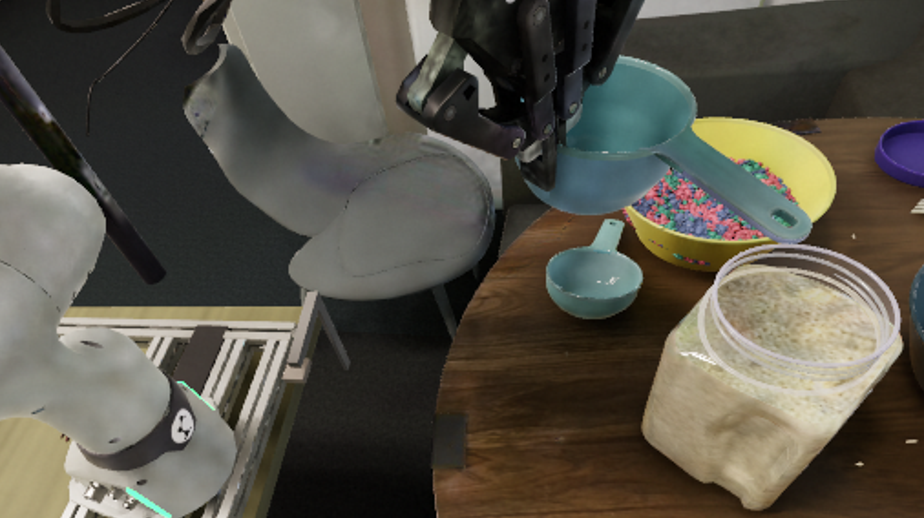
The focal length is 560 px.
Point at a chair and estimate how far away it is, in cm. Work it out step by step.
Position in the image: (340, 194)
Opposite edges: (210, 148), (482, 273)
Size in pixels = √((482 - 210)² + (273 - 148)²) = 299 px
True size ≈ 95.3 cm
Distance from the camera = focal length · true size / size in pixels = 560 · 95.3 / 299 = 178.5 cm
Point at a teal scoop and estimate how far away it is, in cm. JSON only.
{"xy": [614, 170], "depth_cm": 27.0}
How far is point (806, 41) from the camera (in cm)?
126.7
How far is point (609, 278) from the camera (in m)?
0.525
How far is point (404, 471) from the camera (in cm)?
163.2
